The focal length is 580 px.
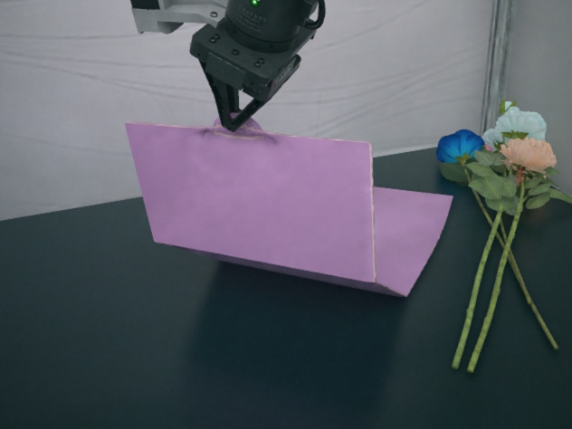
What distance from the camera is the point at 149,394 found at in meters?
0.551

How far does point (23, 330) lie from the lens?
65.1cm

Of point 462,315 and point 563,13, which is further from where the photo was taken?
point 563,13

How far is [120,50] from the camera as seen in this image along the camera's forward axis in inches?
33.95

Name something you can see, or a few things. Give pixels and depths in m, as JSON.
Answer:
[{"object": "pale blue fake peonies", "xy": [501, 133], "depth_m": 0.900}, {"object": "pink wrapping paper sheet", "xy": [272, 213], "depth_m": 0.540}, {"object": "peach fake peonies", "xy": [501, 190], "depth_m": 0.803}]

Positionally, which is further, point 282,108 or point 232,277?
point 282,108

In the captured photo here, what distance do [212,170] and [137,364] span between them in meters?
0.216

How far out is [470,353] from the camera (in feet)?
1.879

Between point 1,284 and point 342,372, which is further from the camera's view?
point 1,284

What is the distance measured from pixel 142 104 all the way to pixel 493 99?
0.620 metres

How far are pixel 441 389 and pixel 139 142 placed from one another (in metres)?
0.373

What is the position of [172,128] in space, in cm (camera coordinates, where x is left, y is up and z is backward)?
(10.7, 8.1, -54.5)

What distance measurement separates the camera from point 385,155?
107.4cm

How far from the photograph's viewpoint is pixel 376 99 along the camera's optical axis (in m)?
1.016

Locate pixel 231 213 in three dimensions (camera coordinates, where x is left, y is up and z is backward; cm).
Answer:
(5.4, 0.1, -56.3)

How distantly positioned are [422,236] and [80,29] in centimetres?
56.9

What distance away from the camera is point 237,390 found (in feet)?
1.799

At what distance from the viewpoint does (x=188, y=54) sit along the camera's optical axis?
892 millimetres
